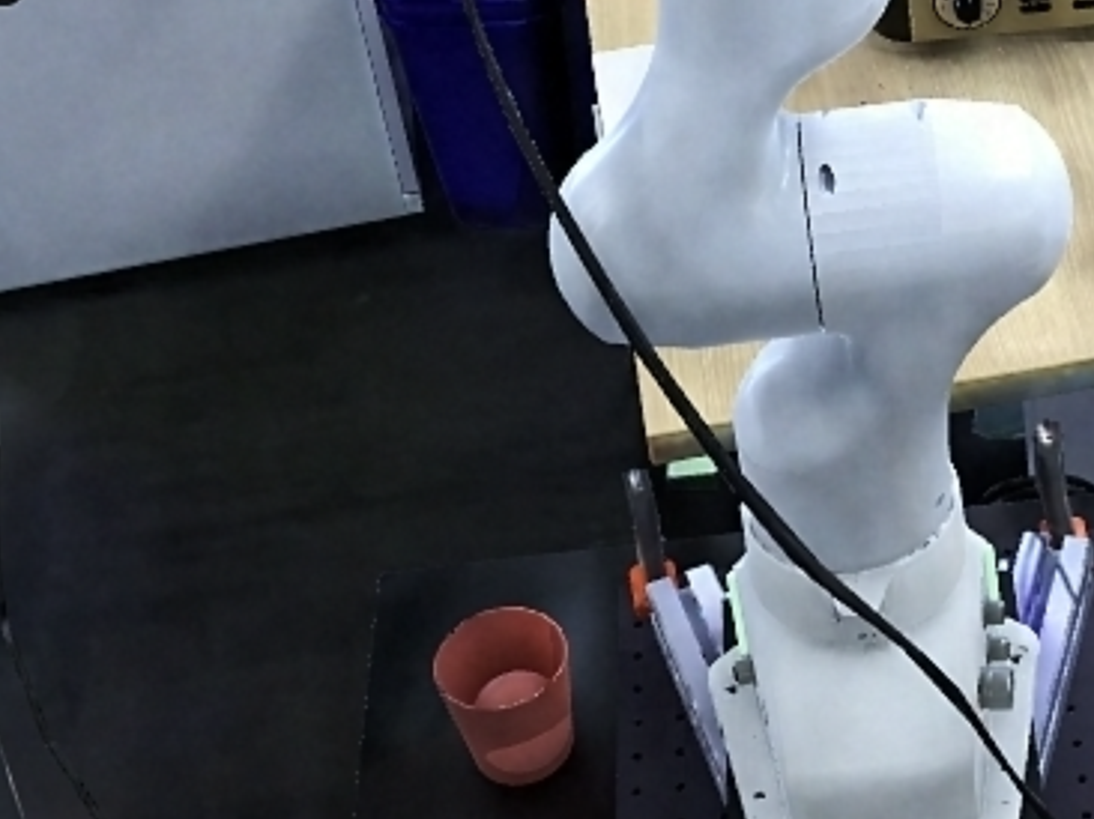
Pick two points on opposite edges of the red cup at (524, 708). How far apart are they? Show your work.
Physical span ≈ 10.1 cm
Edges: (478, 615), (555, 770)
Span in the image = √((555 − 478)² + (770 − 615)²) = 173 px
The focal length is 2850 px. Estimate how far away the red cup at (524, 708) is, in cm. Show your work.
Depth = focal length × physical span ÷ span in the image = 2850 × 10.1 ÷ 173 = 166.4 cm
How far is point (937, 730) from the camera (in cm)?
148.5
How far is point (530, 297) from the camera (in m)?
3.094
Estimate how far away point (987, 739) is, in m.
1.420
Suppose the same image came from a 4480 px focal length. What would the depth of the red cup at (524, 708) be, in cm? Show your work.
Depth = focal length × physical span ÷ span in the image = 4480 × 10.1 ÷ 173 = 261.5 cm
